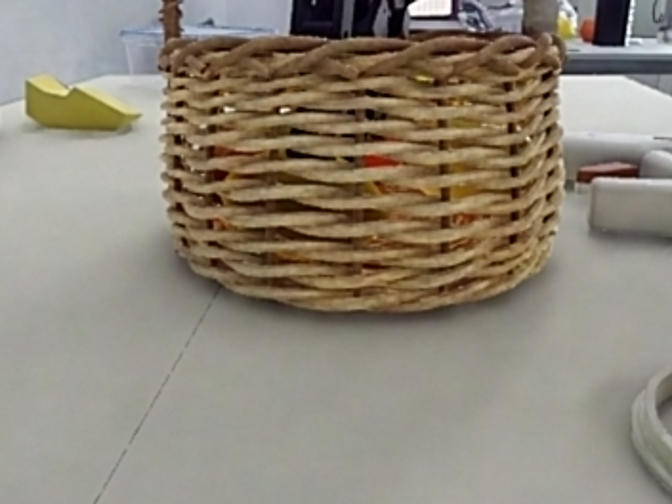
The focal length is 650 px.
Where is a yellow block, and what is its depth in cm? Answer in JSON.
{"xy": [44, 100], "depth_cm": 63.6}
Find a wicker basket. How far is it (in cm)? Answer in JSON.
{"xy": [510, 88], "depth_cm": 26.9}
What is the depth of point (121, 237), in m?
0.362
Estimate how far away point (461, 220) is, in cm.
34.1
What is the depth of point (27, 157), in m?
0.538
